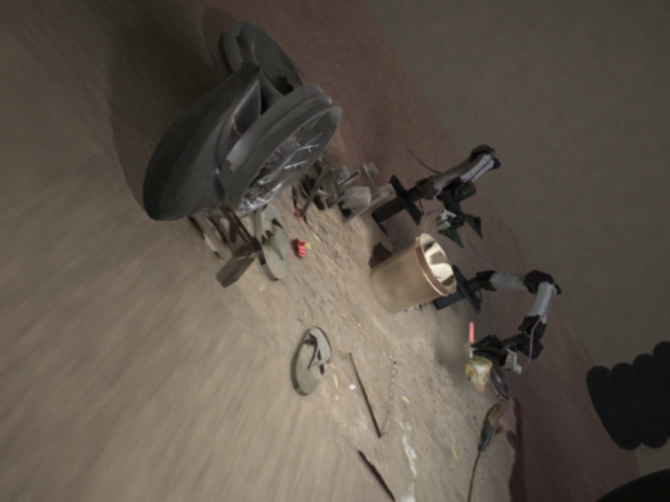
**Question:** Let's figure out how wide the beige plastic bucket is. Answer in centimeters. No need to be exact.
**Answer:** My estimate is 22 centimetres.

**Question:** In this picture, how far from the camera is the beige plastic bucket in centimeters? No need to be exact.
**Answer:** 256 centimetres.

